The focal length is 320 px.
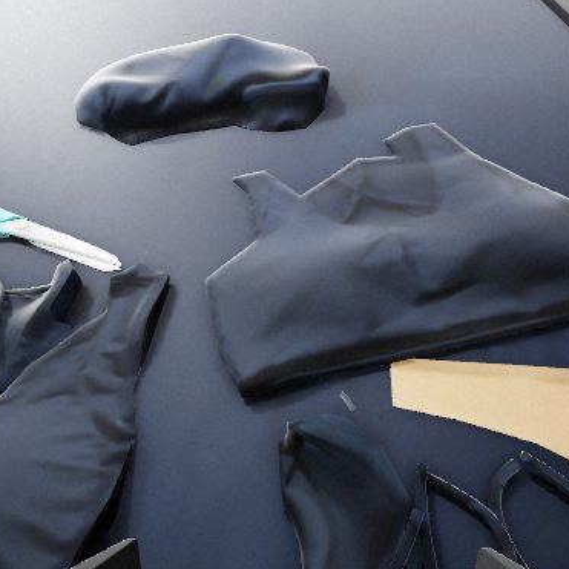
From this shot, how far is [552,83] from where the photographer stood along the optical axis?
0.48m

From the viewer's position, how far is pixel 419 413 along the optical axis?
189mm

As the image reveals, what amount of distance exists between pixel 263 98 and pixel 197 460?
40.0 cm

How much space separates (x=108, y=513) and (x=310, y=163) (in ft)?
1.19

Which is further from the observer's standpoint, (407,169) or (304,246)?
(407,169)

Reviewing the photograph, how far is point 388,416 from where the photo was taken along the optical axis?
7.46 inches

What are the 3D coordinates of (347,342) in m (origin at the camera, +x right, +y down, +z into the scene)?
(0.045, 0.045, 0.216)

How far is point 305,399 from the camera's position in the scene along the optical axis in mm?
202

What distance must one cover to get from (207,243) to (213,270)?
35 millimetres

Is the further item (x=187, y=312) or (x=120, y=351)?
(x=187, y=312)

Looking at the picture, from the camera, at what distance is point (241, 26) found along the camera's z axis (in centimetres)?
65.6

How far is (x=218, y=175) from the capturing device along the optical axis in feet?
1.25

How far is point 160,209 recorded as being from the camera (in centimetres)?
35.0

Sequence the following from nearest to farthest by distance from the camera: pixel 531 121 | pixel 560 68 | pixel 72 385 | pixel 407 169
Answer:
pixel 72 385, pixel 407 169, pixel 531 121, pixel 560 68

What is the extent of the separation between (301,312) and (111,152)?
0.33m

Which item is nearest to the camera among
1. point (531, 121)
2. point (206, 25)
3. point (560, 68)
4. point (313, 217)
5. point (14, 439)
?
point (14, 439)

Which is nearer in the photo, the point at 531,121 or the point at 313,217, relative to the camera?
the point at 313,217

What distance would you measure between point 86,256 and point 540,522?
1.261 ft

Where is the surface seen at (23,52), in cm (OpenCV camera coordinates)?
(-39.0, -32.3, 62.5)

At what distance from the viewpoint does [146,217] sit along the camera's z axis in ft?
1.13

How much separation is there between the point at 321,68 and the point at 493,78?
0.24 metres

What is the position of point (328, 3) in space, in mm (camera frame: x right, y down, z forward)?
(87, -463, 709)

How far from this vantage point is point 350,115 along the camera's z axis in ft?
1.47
